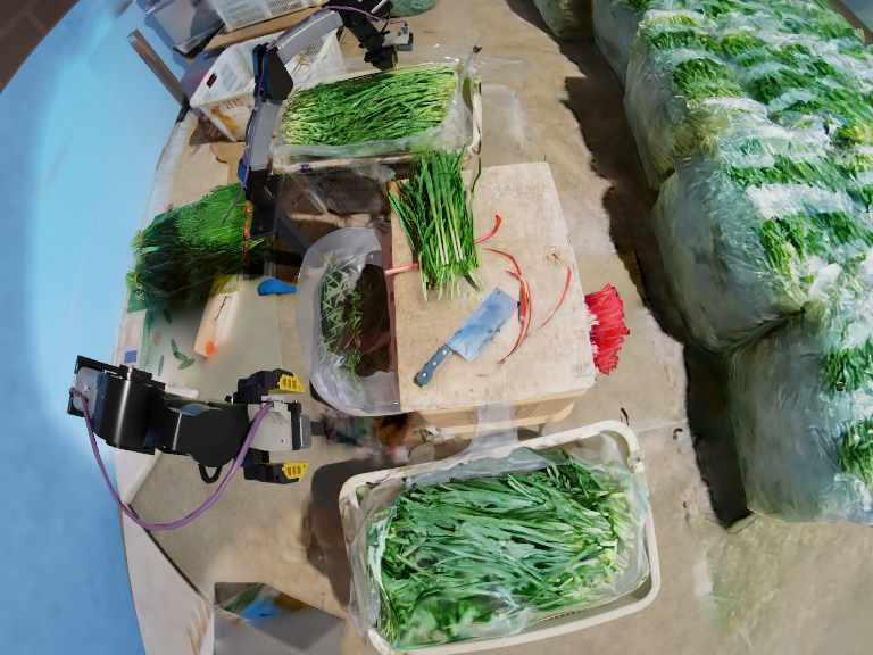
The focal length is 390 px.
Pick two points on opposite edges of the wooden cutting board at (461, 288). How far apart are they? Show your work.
Physical size ≈ 42.5 cm
Edges: (394, 298), (578, 273)
Apparent size = √((578 − 394)² + (298 − 273)²) = 186 px
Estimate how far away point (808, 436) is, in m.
0.63
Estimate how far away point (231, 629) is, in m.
0.80
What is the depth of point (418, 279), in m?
0.89
